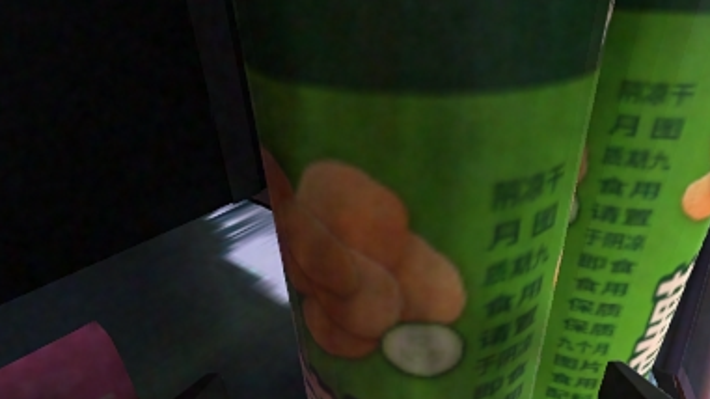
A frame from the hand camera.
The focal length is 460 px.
Prompt: how far is the hand from point (x=28, y=103) at the finger tips
Response: 307 mm.

Prompt: is the gripper right of point (x=153, y=153)
Response: Yes.

Prompt: fingertips to point (x=32, y=230), forward component along the gripper's pointing direction only?
Response: 179 mm.

Prompt: How much farther forward along the approach axis is point (x=153, y=153) than the fingertips?
Response: 250 mm.

